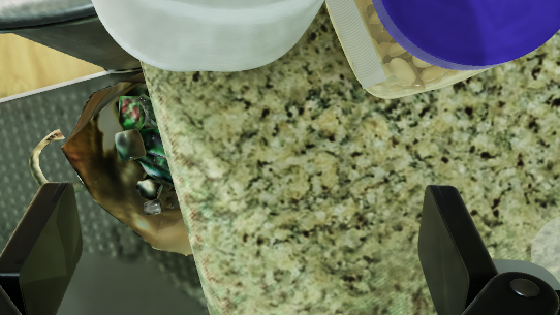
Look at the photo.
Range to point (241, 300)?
approx. 50.5 cm
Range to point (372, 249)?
approx. 50.5 cm
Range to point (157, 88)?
approx. 49.6 cm
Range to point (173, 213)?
approx. 134.3 cm
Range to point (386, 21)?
approx. 33.6 cm
